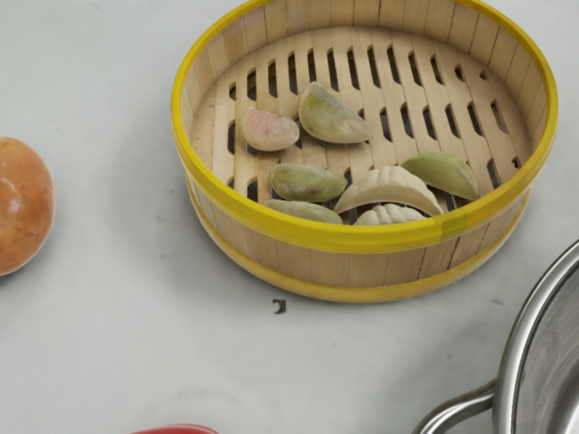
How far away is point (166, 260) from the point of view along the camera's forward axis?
1.071 ft

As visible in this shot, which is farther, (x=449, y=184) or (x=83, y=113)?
(x=83, y=113)

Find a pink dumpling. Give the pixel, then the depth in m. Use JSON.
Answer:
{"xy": [274, 129], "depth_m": 0.320}

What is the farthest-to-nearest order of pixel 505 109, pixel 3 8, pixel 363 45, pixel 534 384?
pixel 3 8 > pixel 363 45 > pixel 505 109 > pixel 534 384

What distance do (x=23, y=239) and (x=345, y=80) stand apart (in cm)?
22.7

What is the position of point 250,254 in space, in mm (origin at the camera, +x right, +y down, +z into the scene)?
(-22, 21, 301)

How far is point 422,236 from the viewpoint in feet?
0.839

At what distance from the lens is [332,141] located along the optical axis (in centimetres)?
33.1

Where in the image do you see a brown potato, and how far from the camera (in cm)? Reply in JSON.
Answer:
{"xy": [16, 189], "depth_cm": 29.7}

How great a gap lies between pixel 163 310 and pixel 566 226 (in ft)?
0.786

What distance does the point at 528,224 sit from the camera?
1.077ft

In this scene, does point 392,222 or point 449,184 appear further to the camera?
point 449,184

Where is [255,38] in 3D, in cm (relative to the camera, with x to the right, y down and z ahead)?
(-2.5, -12.8, 38.9)

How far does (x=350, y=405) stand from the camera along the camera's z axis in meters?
0.271

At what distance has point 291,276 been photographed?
0.298 meters

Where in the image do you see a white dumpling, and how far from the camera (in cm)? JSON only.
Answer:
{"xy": [393, 185], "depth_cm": 28.1}

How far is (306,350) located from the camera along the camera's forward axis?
28.9 cm

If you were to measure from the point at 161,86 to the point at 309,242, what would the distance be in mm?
225

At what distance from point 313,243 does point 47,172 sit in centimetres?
17.9

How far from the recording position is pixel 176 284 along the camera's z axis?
316mm

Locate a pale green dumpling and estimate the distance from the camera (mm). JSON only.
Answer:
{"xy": [321, 120], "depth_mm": 324}
